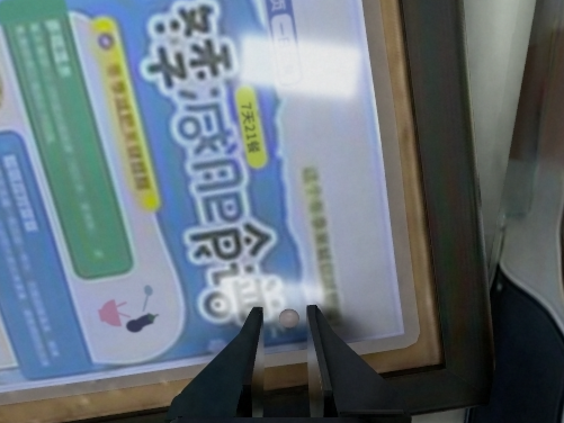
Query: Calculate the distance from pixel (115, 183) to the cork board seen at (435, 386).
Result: 185 millimetres.
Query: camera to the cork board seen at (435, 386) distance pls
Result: 224 millimetres.
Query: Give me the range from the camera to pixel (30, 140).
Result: 201 millimetres.
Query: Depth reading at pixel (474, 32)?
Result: 202 millimetres.
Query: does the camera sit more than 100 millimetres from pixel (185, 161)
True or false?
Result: True.
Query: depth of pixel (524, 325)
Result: 198 millimetres.
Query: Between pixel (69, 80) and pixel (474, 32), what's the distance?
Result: 182 millimetres.
